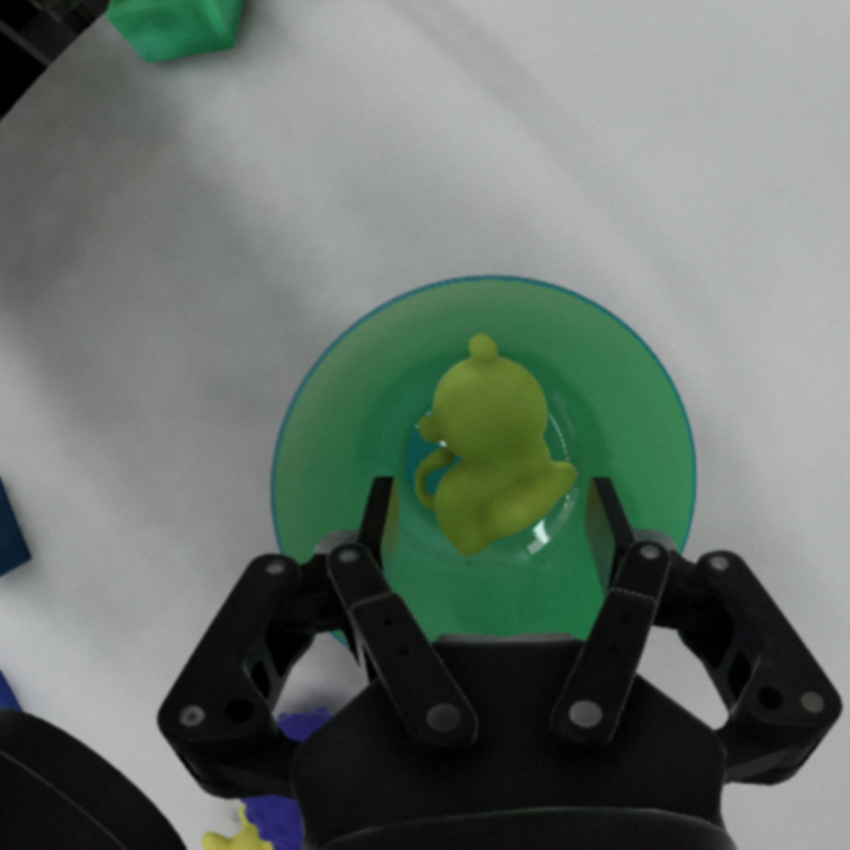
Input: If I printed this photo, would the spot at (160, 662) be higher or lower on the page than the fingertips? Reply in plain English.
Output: In the photo, the spot at (160, 662) appears lower than the fingertips.
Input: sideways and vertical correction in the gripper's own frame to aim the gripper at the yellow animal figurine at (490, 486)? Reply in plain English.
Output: To line the gripper up with the yellow animal figurine at (490, 486) in its own frame, it should move 2 mm to the right and 26 mm down.
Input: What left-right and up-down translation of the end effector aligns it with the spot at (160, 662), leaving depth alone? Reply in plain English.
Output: To aim the arm at the spot at (160, 662), jog it 184 mm to the left and 137 mm down.
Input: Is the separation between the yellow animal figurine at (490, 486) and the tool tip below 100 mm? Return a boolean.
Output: true
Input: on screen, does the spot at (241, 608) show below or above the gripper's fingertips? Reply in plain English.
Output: The spot at (241, 608) appears below the gripper's fingertips in the shot.
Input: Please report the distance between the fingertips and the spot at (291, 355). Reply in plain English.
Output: The spot at (291, 355) sits 126 mm from the gripper's fingertips.
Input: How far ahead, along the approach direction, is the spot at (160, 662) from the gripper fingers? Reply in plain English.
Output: The remaining forward travel before the fingers are even with the spot at (160, 662) is 19 mm.
